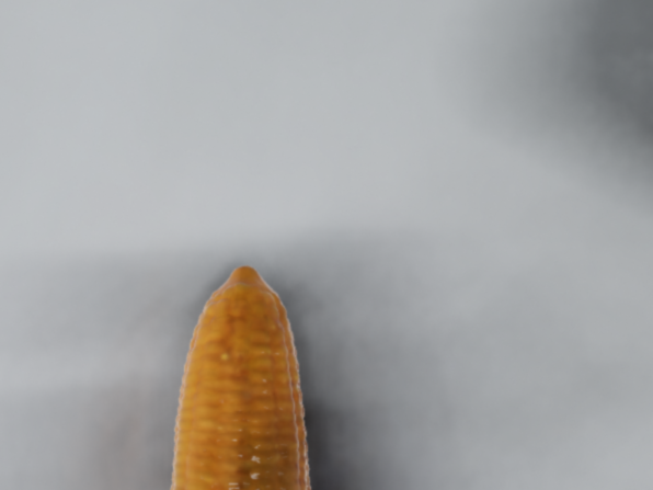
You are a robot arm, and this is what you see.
Q: Roughly how far is the surface at x=345, y=150 from the orange corn cob at x=252, y=377 in the actual scene?
A: About 108mm apart.
Q: From this vantage point, how far off is the orange corn cob at x=252, y=377?
A: Estimated at 183mm.
Q: Checking: how far is the surface at x=536, y=87 from my camera right now?
A: 264mm from the camera.
Q: Guess how far the surface at x=517, y=378 is from the lens.
A: I'd say 238mm.
Q: What's the camera's distance to the surface at x=193, y=266?
A: About 228mm.
Q: What's the camera depth reading for the surface at x=345, y=150?
A: Estimated at 246mm.
Q: depth of the surface at x=572, y=146
A: 260mm, roughly.
Q: What distance is the surface at x=35, y=148 from the camera at?
A: Around 228mm.
